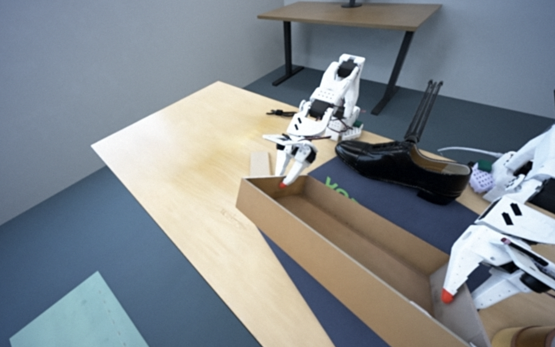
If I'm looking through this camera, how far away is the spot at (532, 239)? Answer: 20.6 centimetres
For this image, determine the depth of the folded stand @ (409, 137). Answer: 51.6 centimetres
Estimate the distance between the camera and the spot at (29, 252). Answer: 123.8 centimetres
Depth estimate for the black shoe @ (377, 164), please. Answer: 44.6 centimetres
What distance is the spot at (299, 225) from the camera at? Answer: 23.0 centimetres
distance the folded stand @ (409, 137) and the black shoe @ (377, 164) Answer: 15.9 centimetres
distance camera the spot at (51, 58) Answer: 126.5 centimetres
